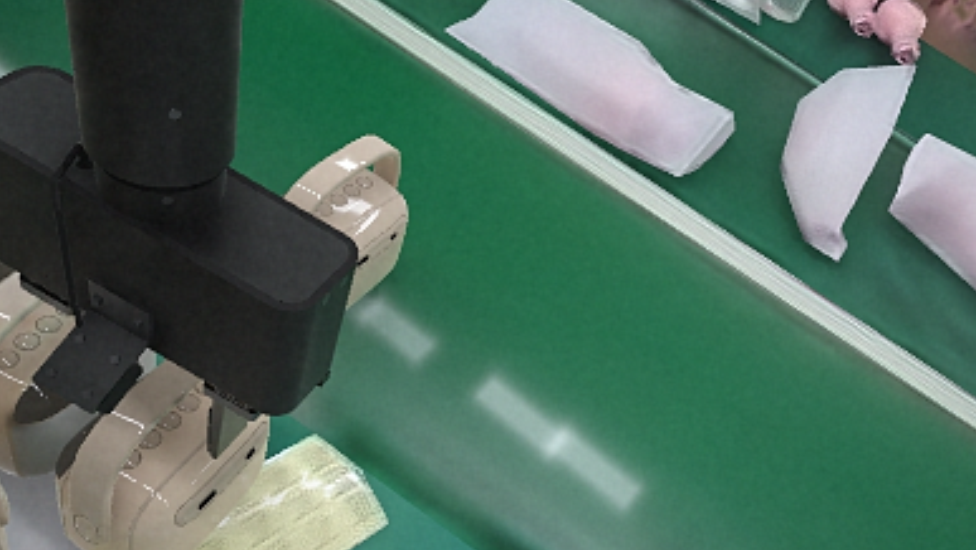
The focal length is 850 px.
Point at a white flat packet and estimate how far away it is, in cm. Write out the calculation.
Location: (684, 122)
Opposite edges: (486, 0), (713, 152)
Size in pixels = √((713 - 486)² + (152 - 0)²) = 273 px
Actual size ≈ 30.2 cm
Distance from the camera = focal length × actual size / size in pixels = 850 × 30.2 / 273 = 94.0 cm
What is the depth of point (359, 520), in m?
0.529
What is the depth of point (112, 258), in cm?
31.3
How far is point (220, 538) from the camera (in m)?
0.490
